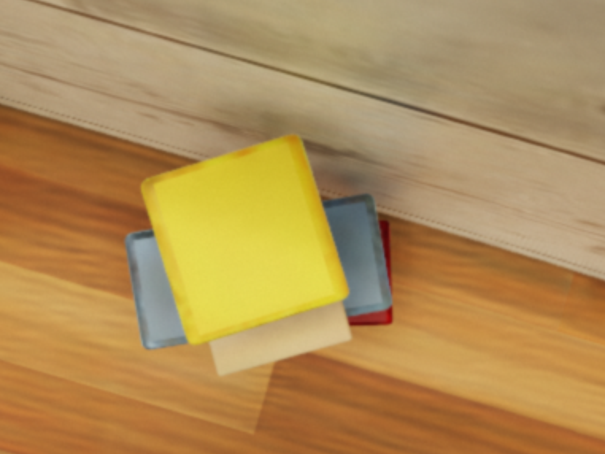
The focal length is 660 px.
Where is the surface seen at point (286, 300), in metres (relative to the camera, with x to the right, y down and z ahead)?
(-0.003, 0.012, 0.110)

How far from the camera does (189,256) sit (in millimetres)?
110

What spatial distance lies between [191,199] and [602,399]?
0.541ft

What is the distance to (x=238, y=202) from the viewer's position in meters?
0.111

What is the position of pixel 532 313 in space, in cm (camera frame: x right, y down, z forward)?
(7.4, 2.8, 21.4)

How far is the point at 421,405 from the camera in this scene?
21.1 cm

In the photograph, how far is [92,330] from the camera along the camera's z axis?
20.9 cm

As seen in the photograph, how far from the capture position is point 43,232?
210 millimetres

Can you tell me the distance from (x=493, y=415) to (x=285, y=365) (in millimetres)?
68

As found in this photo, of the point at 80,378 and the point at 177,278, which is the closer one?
the point at 177,278

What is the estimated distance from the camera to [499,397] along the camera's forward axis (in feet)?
0.695

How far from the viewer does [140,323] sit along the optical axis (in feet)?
0.499

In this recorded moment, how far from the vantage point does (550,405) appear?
0.212 metres

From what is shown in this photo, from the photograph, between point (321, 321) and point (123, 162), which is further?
point (123, 162)

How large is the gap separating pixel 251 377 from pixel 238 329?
10.5 centimetres

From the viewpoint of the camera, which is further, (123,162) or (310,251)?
(123,162)

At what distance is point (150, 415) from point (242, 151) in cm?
12.6
